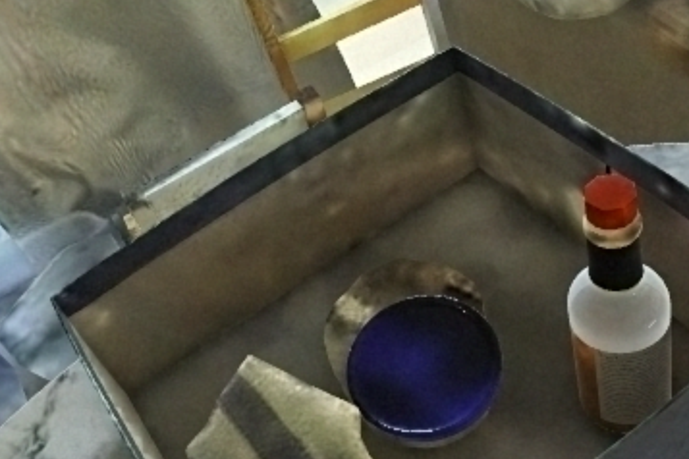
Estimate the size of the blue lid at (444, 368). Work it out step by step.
True size ≈ 8.6 cm
Opposite edges: (347, 368), (503, 368)
Size in the image = 503 − 347 = 156 px
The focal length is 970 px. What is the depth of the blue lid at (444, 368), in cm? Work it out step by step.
Depth = focal length × true size ÷ size in the image = 970 × 8.6 ÷ 156 = 53.5 cm
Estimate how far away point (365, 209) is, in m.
0.680
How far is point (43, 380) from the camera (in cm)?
171.9
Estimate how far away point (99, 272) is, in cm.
59.9
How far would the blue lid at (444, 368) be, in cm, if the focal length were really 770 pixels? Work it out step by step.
Depth = focal length × true size ÷ size in the image = 770 × 8.6 ÷ 156 = 42.4 cm
